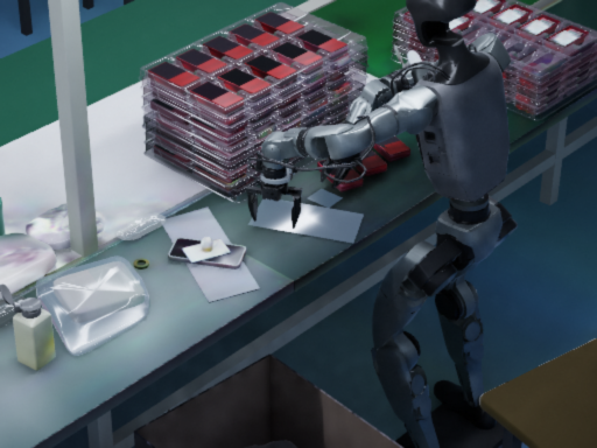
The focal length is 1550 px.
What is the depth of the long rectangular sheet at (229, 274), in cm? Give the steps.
True size ≈ 11.4 cm
Edges: (197, 283), (248, 269)
Size in the image = √((248 - 197)² + (283 - 269)²) = 53 px
Depth = focal length × true size / size in the image = 1550 × 11.4 / 53 = 333.4 cm
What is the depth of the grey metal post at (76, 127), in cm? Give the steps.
True size ≈ 5.8 cm
Edges: (59, 129), (88, 127)
Size in the image = √((88 - 59)² + (129 - 127)²) = 29 px
Depth = focal length × true size / size in the image = 1550 × 5.8 / 29 = 310.0 cm
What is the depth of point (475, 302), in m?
3.810
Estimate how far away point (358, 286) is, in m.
4.164
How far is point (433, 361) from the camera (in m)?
4.191
